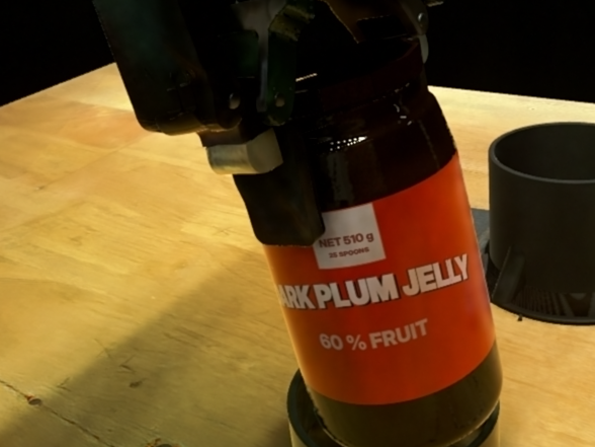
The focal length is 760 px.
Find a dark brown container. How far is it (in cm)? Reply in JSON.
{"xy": [387, 203], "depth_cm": 22.0}
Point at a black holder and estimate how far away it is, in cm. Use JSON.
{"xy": [571, 267], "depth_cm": 35.9}
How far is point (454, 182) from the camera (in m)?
0.235
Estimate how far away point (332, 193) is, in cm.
22.0
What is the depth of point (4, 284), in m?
0.459
